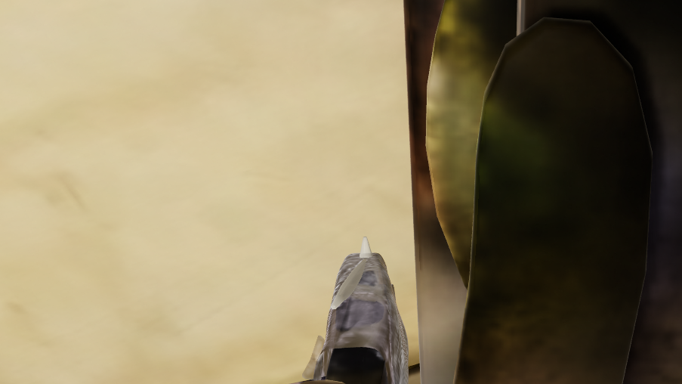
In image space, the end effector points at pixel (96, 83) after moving up.
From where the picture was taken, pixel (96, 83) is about 11.2 inches away.
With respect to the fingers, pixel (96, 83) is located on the left.
